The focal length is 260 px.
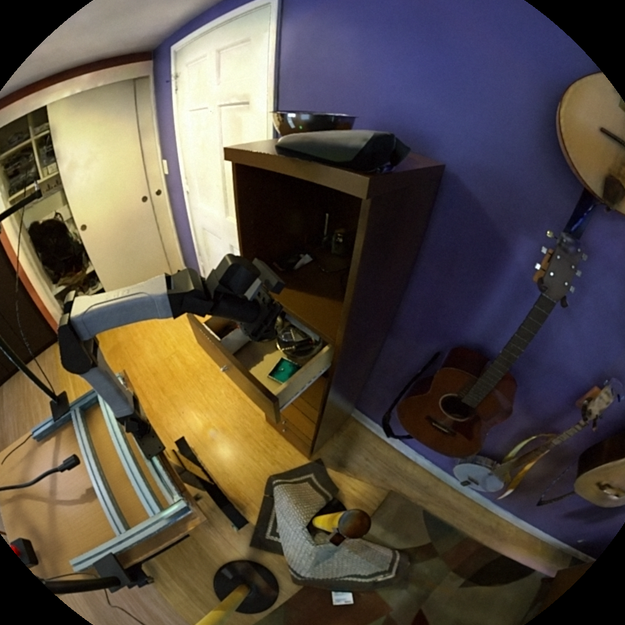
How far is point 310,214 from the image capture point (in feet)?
2.672

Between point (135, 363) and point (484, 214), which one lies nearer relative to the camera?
point (484, 214)

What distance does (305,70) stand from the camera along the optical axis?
0.621 meters

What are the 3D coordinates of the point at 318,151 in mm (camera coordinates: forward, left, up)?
(334, -10, 235)

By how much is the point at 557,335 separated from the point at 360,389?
908 mm

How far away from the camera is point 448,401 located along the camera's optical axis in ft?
2.419

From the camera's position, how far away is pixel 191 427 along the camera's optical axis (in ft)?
4.696

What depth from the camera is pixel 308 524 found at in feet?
3.435

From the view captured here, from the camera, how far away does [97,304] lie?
0.323 meters

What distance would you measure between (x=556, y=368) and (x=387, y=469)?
1.125 m

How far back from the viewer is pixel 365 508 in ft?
3.795

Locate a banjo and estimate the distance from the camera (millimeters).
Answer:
(492, 476), 816 millimeters

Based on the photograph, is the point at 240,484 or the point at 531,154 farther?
the point at 240,484

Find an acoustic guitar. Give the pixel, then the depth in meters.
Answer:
[469,387], 0.663 meters

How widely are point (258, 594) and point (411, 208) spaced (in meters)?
1.698

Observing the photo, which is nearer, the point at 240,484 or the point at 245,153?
the point at 245,153

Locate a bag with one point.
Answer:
(337, 144)

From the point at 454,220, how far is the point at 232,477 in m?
1.594

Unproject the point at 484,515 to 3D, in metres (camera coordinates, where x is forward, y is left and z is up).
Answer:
(1.040, -1.088, -1.279)

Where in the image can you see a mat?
(356,571)

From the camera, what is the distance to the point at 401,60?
1.438ft
